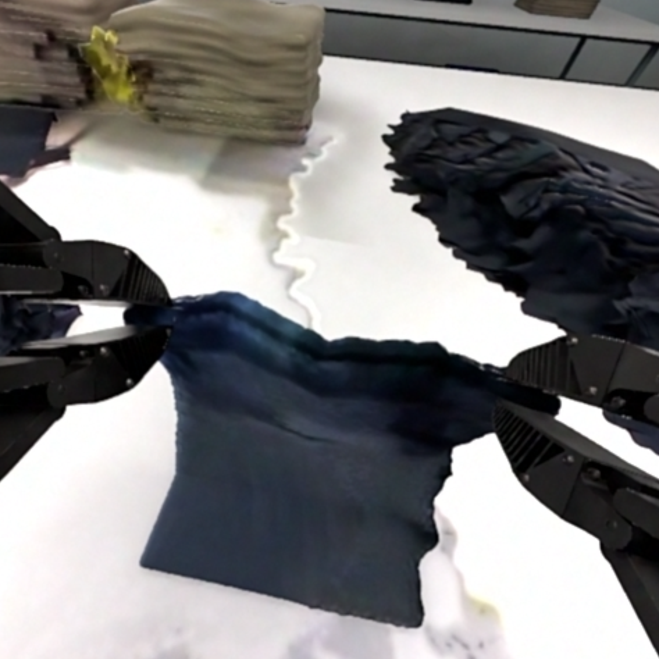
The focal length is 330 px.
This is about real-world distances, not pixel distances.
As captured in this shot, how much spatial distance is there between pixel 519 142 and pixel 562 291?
0.408 meters

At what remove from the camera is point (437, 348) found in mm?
176

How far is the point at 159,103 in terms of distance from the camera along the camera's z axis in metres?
0.711

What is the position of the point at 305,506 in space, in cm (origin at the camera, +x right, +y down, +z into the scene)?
(-2.5, 16.1, 30.4)

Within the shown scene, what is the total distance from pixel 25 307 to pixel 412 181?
67.7 cm

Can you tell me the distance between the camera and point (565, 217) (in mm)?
548

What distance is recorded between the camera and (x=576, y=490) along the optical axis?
0.113m

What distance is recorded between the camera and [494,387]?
0.551ft

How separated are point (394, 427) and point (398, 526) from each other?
5.38 inches

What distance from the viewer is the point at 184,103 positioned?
703 millimetres

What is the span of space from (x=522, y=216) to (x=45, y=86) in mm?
1077

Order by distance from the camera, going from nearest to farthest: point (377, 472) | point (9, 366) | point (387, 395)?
1. point (9, 366)
2. point (387, 395)
3. point (377, 472)

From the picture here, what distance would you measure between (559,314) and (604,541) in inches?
18.85

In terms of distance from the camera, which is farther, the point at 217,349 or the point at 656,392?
the point at 217,349

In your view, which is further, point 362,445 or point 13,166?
point 13,166

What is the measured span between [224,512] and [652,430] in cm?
46.8

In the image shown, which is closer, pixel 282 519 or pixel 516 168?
pixel 282 519

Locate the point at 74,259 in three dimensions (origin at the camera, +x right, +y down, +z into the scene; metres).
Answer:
(-0.085, -0.023, 0.099)

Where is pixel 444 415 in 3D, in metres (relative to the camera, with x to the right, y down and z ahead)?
(0.068, 0.052, 0.212)

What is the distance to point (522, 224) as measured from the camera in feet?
1.879

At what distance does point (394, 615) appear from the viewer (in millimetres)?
270

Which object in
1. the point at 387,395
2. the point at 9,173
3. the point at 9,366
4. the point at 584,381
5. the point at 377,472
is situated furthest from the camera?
the point at 9,173

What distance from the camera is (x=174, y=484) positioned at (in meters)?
0.296
